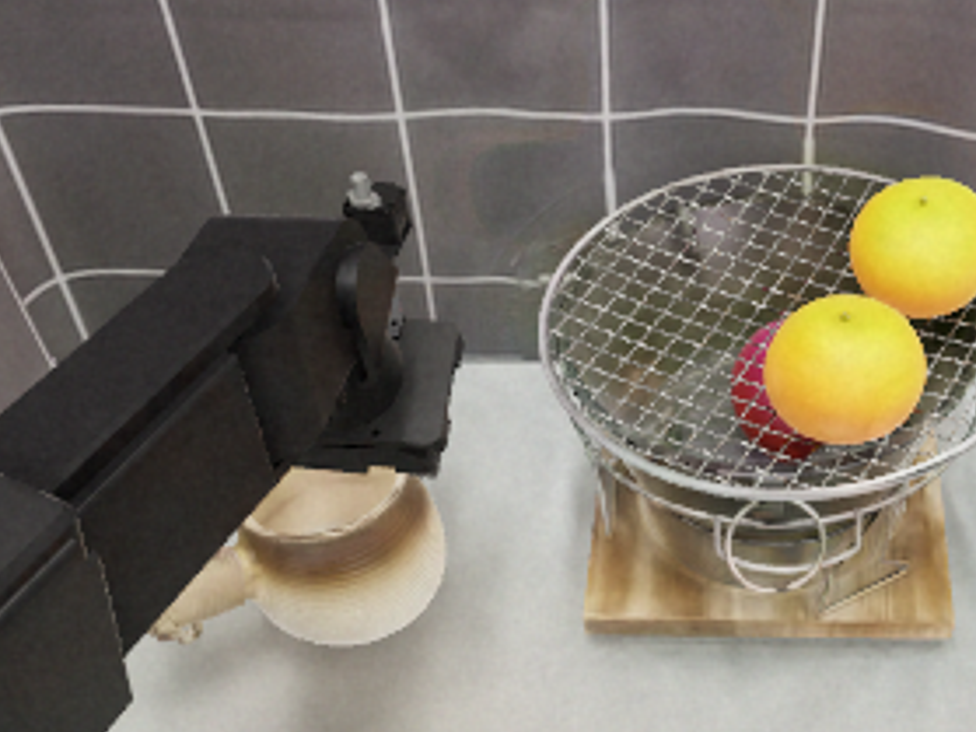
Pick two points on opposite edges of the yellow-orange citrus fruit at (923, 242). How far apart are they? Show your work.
Real size ≈ 7.0 cm
Edge pixels: (923, 178), (923, 317)
Size in pixels = 317 - 178 = 139 px
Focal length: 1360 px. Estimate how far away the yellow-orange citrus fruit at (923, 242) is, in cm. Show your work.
Depth = focal length × real size / size in pixels = 1360 × 7.0 / 139 = 68.5 cm
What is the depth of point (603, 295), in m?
0.784
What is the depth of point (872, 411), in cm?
62.3
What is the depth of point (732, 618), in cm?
76.6
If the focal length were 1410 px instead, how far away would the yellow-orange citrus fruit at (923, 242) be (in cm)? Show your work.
Depth = focal length × real size / size in pixels = 1410 × 7.0 / 139 = 71.0 cm
